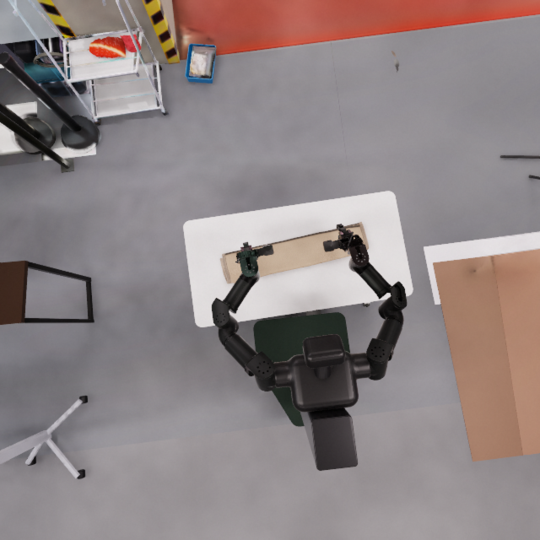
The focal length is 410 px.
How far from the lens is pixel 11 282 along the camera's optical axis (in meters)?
2.170

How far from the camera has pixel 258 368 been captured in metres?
1.586

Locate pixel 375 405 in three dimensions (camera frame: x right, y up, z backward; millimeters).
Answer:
(752, -961, -2893)

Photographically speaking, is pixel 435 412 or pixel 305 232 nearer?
pixel 305 232

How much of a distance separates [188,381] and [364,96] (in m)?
2.551

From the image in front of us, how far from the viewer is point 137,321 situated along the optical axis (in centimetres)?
299.8

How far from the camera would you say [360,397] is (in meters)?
2.902

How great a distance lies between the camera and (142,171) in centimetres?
314.6

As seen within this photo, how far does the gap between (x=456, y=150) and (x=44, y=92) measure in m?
2.952

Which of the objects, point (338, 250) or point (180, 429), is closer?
point (338, 250)

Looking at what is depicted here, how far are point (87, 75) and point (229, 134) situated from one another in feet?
3.409

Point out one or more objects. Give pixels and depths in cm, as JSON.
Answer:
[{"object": "rack", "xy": [132, 96], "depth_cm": 313.8}, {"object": "red wedge", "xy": [112, 47], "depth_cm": 271.9}, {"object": "post", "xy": [74, 134], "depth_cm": 314.9}, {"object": "blue bin", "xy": [195, 78], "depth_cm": 317.5}]

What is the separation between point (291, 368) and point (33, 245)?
2462 millimetres

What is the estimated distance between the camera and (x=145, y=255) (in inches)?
120.50

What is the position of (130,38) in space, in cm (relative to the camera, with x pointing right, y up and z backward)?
(-92.2, 152.8, -269.0)

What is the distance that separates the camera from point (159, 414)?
2.909m

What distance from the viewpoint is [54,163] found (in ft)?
10.389

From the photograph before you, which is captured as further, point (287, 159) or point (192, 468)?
point (287, 159)
